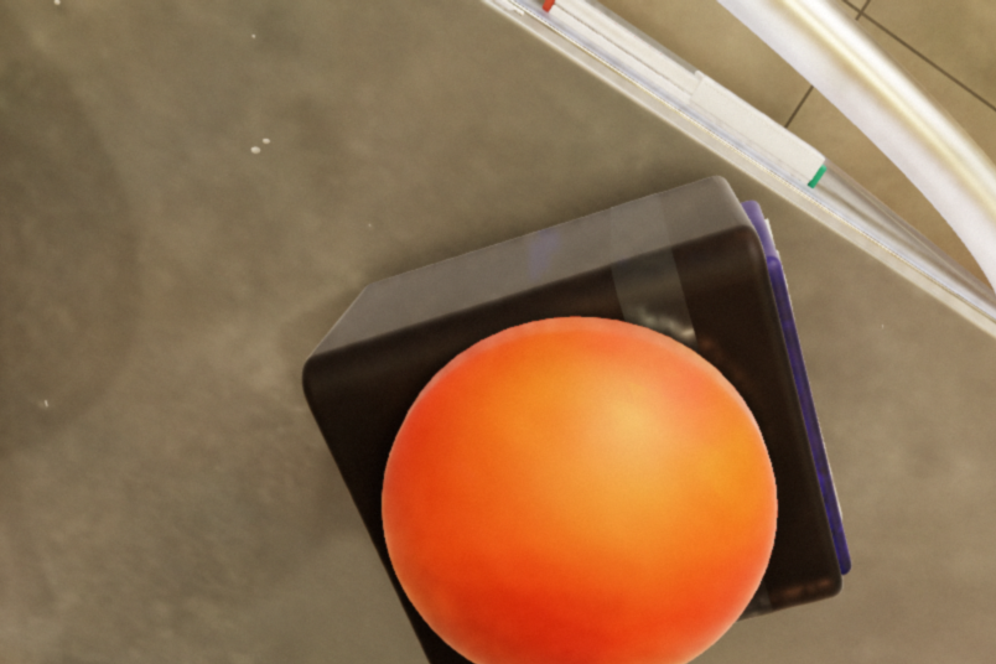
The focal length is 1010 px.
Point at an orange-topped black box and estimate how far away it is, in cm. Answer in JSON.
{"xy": [537, 404], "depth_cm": 19.3}
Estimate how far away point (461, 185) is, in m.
0.277
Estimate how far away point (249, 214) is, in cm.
28.2
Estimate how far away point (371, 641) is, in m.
0.344
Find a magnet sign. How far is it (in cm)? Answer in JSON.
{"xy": [758, 131], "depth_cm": 31.6}
